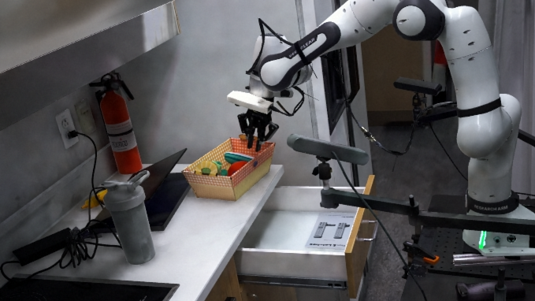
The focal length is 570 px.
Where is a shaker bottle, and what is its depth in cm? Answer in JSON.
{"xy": [132, 242], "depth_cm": 145.2}
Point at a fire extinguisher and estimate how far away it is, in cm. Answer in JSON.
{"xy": [115, 129], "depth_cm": 195.2}
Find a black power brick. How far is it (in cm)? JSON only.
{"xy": [39, 249], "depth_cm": 157.3}
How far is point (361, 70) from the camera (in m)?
2.551
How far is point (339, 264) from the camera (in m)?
1.552
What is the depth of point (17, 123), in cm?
162.8
